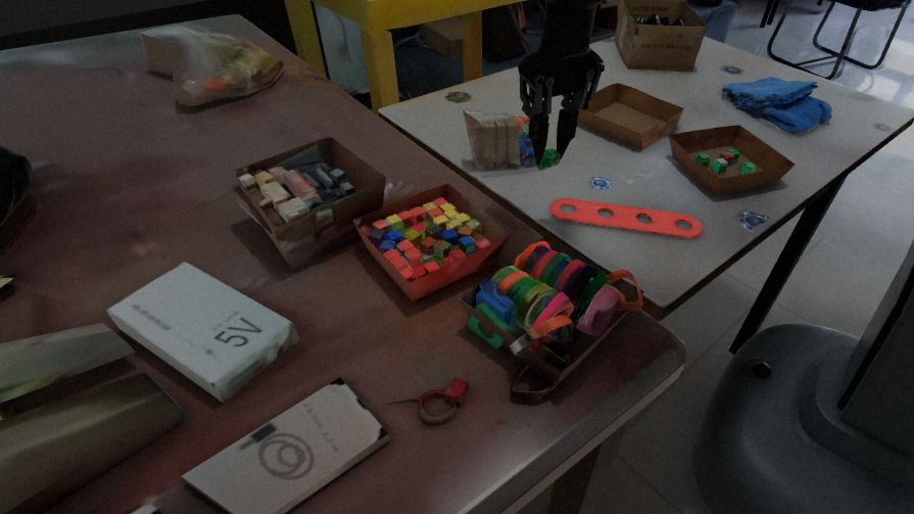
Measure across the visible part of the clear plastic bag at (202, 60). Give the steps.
Actual size: about 18.9 cm
Opposite edges: (153, 71), (261, 49)
Size in pixels = sqrt((261 - 153)^2 + (71 - 49)^2) = 110 px
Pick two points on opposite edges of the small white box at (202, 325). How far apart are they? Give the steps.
Actual size: about 9.0 cm
Opposite edges: (173, 366), (230, 287)
Size in pixels = sqrt((230 - 173)^2 + (366 - 287)^2) = 97 px
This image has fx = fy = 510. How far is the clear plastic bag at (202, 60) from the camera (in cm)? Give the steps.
Distance from the camera = focal length * actual size / size in pixels = 510 * 18.9 / 110 = 87.6 cm
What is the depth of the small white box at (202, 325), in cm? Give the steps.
Distance from the camera = focal length * actual size / size in pixels = 510 * 9.0 / 97 = 47.3 cm
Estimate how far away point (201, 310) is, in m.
0.49
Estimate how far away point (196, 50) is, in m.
0.83
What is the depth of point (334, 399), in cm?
44.6
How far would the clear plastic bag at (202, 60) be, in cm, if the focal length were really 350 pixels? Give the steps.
Distance from the camera = focal length * actual size / size in pixels = 350 * 18.9 / 110 = 60.1 cm
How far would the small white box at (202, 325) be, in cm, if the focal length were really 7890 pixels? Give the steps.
Distance from the camera = focal length * actual size / size in pixels = 7890 * 9.0 / 97 = 732.1 cm
